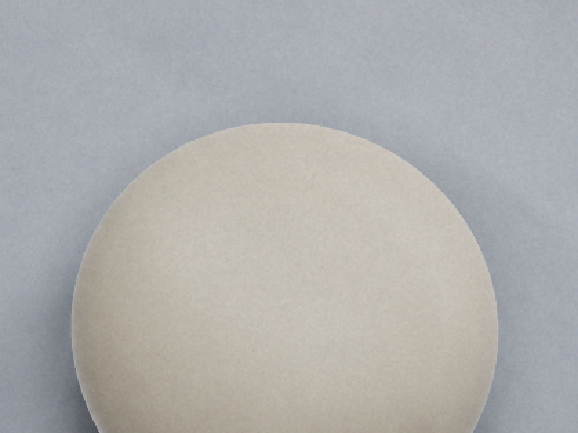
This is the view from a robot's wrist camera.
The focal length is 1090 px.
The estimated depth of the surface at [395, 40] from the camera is 0.229 m.
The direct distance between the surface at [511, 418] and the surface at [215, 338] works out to 0.066 m.
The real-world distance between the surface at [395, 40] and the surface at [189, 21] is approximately 0.043 m.
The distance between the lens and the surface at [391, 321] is 0.161 m.
